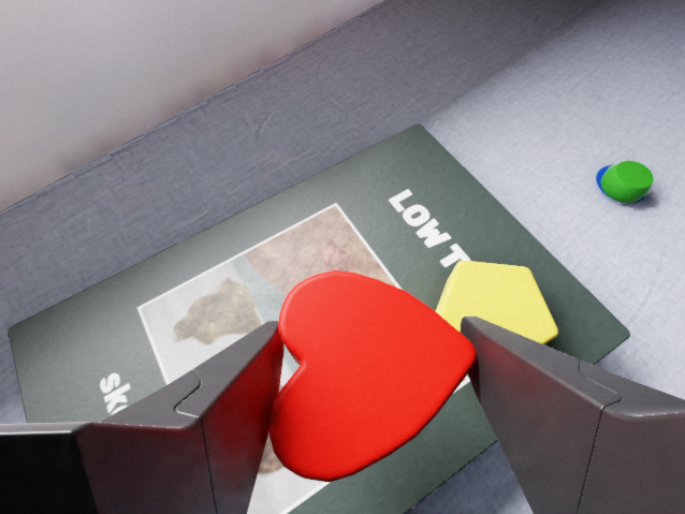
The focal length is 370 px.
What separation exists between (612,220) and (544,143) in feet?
0.24

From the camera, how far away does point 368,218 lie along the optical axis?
7.92 inches

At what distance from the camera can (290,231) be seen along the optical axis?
0.20 meters

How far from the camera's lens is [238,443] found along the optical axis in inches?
2.79

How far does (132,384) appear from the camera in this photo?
0.538 ft

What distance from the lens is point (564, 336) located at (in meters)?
0.17

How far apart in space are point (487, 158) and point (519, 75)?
9.6 centimetres

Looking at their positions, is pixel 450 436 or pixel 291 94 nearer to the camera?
pixel 450 436

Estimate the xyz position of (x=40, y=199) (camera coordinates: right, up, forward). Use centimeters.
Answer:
(-20.9, 4.0, 25.3)

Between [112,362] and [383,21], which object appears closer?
[112,362]

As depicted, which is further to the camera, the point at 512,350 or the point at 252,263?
the point at 252,263

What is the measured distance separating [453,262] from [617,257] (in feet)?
0.38

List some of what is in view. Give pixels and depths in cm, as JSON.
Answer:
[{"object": "red heart", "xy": [407, 360], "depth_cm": 9.4}, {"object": "green toy", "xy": [631, 184], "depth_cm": 22.9}]

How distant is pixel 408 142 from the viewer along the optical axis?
22.6 centimetres

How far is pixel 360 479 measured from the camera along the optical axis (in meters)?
0.15

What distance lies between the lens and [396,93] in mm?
293

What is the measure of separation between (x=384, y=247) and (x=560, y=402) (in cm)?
13.2

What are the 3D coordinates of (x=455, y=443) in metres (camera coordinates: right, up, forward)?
(0.047, -0.077, 0.151)
